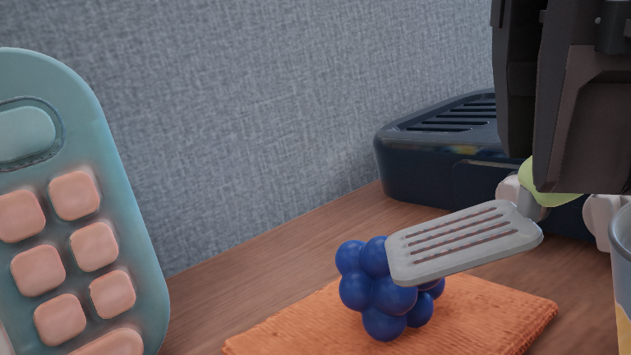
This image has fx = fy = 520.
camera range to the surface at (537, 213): 134 millimeters.
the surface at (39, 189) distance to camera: 199 millimeters.
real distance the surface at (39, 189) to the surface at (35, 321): 51 millimeters.
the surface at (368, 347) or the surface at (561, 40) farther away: The surface at (368, 347).
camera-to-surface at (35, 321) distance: 200 millimeters.
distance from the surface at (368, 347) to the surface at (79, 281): 120 millimeters.
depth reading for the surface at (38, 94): 196 millimeters.
